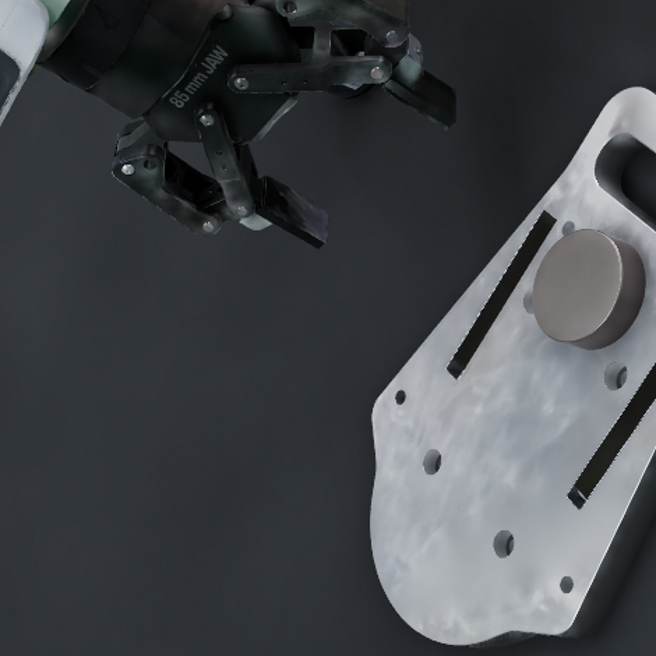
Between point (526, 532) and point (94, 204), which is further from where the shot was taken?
Point (94, 204).
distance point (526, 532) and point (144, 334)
16.2 inches.
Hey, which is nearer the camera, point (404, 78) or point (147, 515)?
Point (404, 78).
